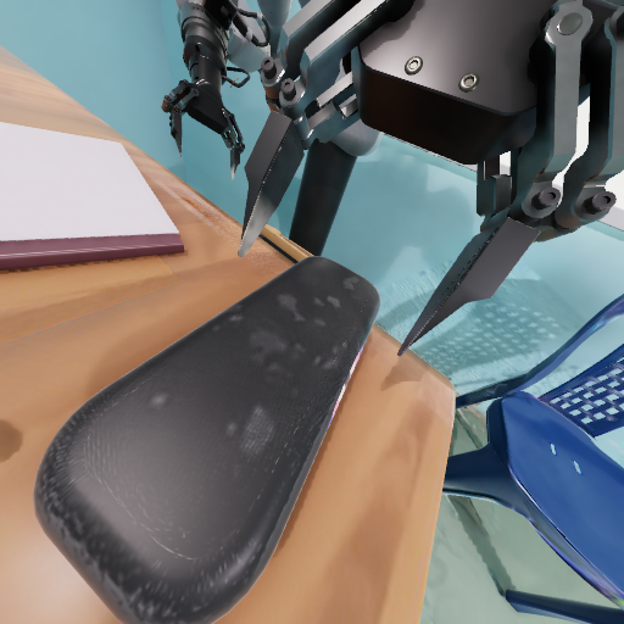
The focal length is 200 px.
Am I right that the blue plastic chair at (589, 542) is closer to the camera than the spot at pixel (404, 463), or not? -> nope
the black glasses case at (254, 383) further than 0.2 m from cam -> nope
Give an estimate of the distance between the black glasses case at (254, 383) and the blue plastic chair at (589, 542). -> 0.795 m
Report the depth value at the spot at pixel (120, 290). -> 0.113 m
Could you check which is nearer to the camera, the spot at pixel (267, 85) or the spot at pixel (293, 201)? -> the spot at pixel (267, 85)
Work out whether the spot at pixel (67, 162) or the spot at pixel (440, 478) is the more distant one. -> the spot at pixel (67, 162)
